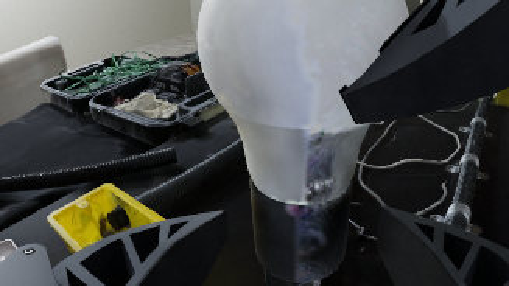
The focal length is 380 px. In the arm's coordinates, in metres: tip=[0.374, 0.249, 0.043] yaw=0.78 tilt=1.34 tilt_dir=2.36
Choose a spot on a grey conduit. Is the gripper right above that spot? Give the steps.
Grey conduit: pixel (164, 195)
Spot straight below the gripper: (301, 269)
Gap right in the image ≈ -0.133 m
Gap up in the image ≈ 0.183 m
Image right, in the arm's axes = (cos(yaw), sin(yaw)) = (cos(0.78), sin(0.78)) = (0.711, 0.703)
Image up, in the arm's axes = (-sin(yaw), cos(yaw)) = (-0.703, 0.711)
Move = gap right × image right + gap up × image up = -0.133 × (0.711, 0.703) + 0.183 × (-0.703, 0.711) = (-0.223, 0.037) m
New position = tip + move = (0.374, 0.249) + (-0.223, 0.037) = (0.151, 0.286) m
Distance to move = √((-0.223)² + 0.037²) = 0.226 m
Lined up (within 0.02 m)? 0.226 ≥ 0.02, so no
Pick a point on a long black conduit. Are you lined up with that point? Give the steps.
Long black conduit: pixel (112, 168)
Spot straight below the gripper: (301, 269)
Gap right in the image ≈ -0.213 m
Gap up in the image ≈ 0.229 m
Image right, in the arm's axes = (cos(yaw), sin(yaw)) = (cos(0.78), sin(0.78)) = (0.711, 0.703)
Image up, in the arm's axes = (-sin(yaw), cos(yaw)) = (-0.703, 0.711)
Move = gap right × image right + gap up × image up = -0.213 × (0.711, 0.703) + 0.229 × (-0.703, 0.711) = (-0.312, 0.013) m
New position = tip + move = (0.374, 0.249) + (-0.312, 0.013) = (0.062, 0.262) m
Distance to move = √((-0.312)² + 0.013²) = 0.312 m
Lined up (within 0.02 m)? 0.312 ≥ 0.02, so no
